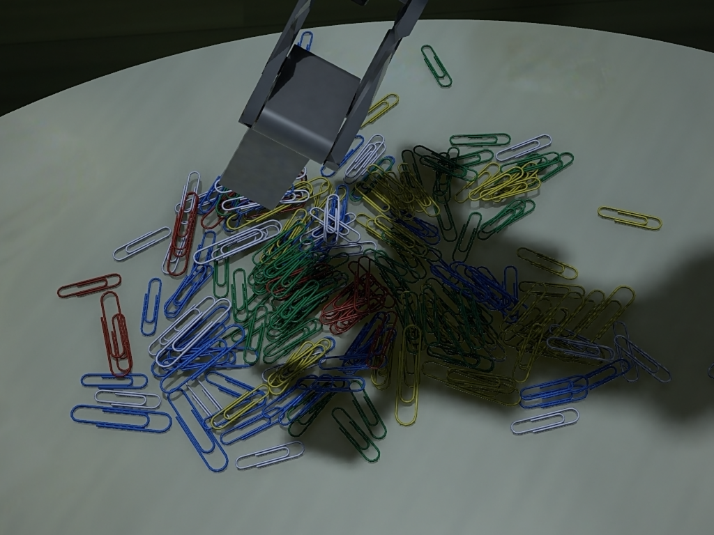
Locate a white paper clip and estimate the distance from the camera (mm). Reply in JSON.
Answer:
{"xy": [282, 445], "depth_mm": 527}

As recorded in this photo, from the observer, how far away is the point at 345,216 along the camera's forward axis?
0.590 meters

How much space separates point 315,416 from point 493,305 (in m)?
0.100

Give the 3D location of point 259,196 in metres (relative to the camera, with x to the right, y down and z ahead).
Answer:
(-0.034, -0.025, 0.411)

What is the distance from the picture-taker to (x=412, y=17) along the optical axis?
322 millimetres

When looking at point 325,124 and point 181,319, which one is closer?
point 325,124

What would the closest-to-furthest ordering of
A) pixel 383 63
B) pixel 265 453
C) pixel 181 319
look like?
pixel 383 63 < pixel 265 453 < pixel 181 319

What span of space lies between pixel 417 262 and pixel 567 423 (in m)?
0.108

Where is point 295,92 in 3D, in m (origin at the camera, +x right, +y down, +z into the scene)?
(-0.018, -0.050, 0.332)

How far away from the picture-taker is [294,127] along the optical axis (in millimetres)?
328

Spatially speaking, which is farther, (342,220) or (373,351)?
(342,220)

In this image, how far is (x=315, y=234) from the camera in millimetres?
581

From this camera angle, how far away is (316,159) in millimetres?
333

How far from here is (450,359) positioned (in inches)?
21.45

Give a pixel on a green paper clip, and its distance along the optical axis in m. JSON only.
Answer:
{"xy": [281, 338], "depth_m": 0.553}

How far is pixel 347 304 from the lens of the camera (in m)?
0.556

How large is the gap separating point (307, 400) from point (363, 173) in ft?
0.430

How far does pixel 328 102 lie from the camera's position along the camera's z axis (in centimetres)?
33.5

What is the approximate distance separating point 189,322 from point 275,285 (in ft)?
0.153
